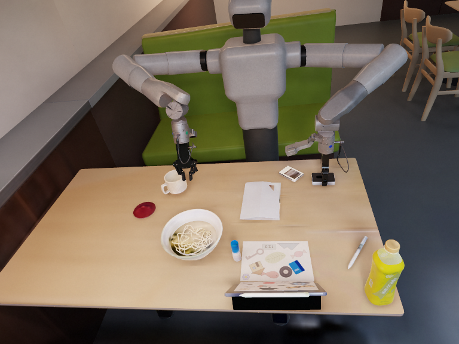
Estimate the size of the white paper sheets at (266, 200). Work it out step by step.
Physical span ≈ 14.8 cm
Endpoints: (242, 200), (280, 201)
Span in pixels = √((280 − 242)² + (201 − 200)²) = 38 px
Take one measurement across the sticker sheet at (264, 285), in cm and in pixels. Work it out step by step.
Physical span ≈ 21.7 cm
Endpoints: (237, 286), (315, 285)
Span in pixels = √((315 − 237)² + (286 − 285)²) = 78 px
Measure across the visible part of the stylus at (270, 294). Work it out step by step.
Physical span ≈ 17.1 cm
Endpoints: (239, 295), (309, 294)
Span in pixels = √((309 − 239)² + (295 − 294)²) = 70 px
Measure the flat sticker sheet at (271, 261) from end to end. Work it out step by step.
Physical span ≈ 22.1 cm
Endpoints: (241, 261), (310, 261)
Span in pixels = 310 − 241 = 69 px
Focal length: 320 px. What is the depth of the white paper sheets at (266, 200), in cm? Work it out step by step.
Distance = focal length × physical span ÷ span in pixels = 320 × 14.8 ÷ 38 = 124.6 cm
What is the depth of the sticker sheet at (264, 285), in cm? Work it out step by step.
Distance = focal length × physical span ÷ span in pixels = 320 × 21.7 ÷ 78 = 89.0 cm
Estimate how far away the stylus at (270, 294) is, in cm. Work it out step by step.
Distance = focal length × physical span ÷ span in pixels = 320 × 17.1 ÷ 70 = 78.2 cm
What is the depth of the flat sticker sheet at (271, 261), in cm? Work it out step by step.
Distance = focal length × physical span ÷ span in pixels = 320 × 22.1 ÷ 69 = 102.5 cm
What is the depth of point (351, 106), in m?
1.056
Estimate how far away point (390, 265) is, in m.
0.756
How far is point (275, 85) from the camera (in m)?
1.269
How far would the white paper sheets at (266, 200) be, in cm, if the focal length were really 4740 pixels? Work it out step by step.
Distance = focal length × physical span ÷ span in pixels = 4740 × 14.8 ÷ 38 = 1846.1 cm
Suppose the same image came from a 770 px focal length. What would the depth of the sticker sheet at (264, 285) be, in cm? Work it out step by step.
Distance = focal length × physical span ÷ span in pixels = 770 × 21.7 ÷ 78 = 214.2 cm
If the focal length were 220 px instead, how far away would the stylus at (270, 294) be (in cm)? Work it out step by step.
Distance = focal length × physical span ÷ span in pixels = 220 × 17.1 ÷ 70 = 53.7 cm
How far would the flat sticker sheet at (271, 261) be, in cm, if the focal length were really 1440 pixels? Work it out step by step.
Distance = focal length × physical span ÷ span in pixels = 1440 × 22.1 ÷ 69 = 461.2 cm
